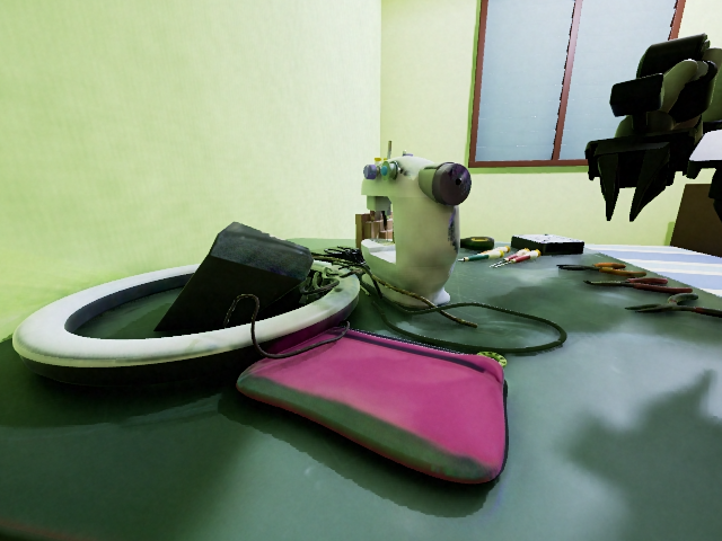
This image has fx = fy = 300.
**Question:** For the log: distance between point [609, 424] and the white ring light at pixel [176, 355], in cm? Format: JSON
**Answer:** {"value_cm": 25.8}

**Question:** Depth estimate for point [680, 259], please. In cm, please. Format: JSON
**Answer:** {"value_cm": 161.3}

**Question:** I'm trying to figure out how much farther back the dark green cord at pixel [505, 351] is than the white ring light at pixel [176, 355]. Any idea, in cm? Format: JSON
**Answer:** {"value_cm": 5.1}

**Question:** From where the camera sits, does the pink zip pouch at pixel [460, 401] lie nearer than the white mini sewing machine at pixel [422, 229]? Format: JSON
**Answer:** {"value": true}

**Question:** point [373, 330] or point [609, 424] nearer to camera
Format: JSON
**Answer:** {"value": "point [609, 424]"}

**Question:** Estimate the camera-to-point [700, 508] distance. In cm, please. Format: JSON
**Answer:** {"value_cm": 12.4}

